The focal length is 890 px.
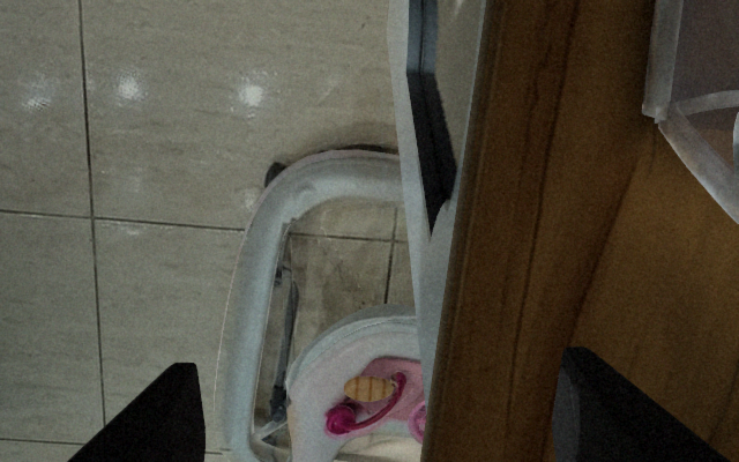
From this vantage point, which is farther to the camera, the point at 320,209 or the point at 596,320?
the point at 320,209

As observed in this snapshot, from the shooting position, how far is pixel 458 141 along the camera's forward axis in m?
0.494

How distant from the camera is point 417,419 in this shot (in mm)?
1009

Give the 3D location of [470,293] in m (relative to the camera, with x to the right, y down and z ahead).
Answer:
(0.033, 0.021, 0.292)

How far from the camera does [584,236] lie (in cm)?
28.1

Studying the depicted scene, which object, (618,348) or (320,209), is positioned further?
(320,209)

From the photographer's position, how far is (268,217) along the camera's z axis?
48.97 inches

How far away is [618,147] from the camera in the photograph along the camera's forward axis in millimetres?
266

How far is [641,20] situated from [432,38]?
427 millimetres

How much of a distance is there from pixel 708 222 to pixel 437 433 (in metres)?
0.119

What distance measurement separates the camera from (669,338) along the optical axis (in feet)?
0.987

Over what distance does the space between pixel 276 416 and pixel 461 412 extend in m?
0.974

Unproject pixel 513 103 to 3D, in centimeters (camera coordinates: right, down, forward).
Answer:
(4.2, -3.7, 25.9)

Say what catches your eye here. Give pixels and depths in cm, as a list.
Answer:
- baby walker (345, 395): 105.8 cm

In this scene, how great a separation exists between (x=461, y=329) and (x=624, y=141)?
0.082m

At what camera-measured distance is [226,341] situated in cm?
135.0

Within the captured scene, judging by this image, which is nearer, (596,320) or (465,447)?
(596,320)

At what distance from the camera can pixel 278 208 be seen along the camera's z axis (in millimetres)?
1237
